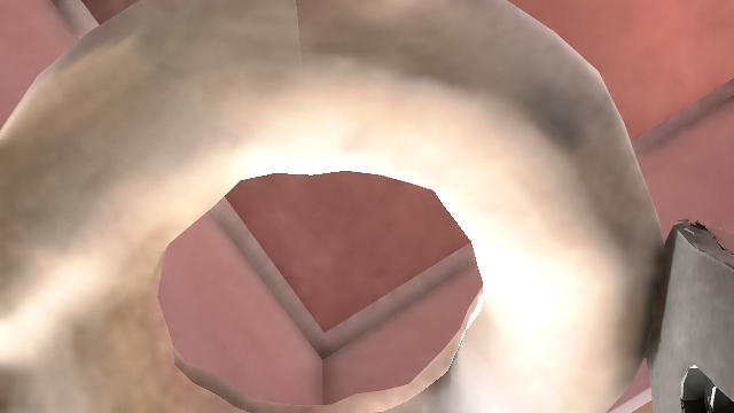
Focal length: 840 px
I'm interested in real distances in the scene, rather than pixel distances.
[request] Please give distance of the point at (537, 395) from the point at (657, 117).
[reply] 22 centimetres or so.
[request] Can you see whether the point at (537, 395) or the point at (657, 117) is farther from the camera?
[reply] The farther one is the point at (657, 117).
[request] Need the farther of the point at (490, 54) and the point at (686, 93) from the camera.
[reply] The more distant is the point at (686, 93).
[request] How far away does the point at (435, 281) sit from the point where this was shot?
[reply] About 29 centimetres.
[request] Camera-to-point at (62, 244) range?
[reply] Approximately 6 centimetres.
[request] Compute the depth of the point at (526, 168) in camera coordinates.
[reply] Estimated at 6 centimetres.
